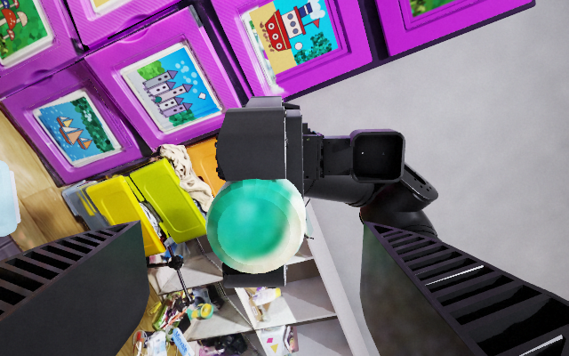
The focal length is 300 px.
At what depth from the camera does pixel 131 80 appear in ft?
3.012

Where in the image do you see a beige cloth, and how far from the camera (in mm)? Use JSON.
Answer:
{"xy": [190, 185], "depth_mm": 1046}

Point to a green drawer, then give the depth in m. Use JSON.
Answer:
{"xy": [178, 204], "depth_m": 1.063}

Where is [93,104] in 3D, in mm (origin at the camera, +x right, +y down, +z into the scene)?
(-628, -242, 1001)

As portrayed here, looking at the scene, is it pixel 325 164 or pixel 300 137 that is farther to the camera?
pixel 325 164

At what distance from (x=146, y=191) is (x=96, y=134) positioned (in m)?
0.264

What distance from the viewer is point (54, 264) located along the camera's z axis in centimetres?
6.3

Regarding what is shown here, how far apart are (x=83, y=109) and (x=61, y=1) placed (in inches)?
12.54

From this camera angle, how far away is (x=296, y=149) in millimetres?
218

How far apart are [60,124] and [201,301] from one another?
113.3 cm

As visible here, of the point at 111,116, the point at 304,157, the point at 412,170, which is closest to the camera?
the point at 304,157

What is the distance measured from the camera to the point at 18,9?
3.062ft

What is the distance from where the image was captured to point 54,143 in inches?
42.68

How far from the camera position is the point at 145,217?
1.059 m

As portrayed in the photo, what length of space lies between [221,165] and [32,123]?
4.176 feet

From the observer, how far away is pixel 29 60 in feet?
3.143

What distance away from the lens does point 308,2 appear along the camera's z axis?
0.819 m

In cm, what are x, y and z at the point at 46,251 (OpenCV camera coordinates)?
(-5.1, 1.6, 6.6)

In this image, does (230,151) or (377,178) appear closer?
(230,151)
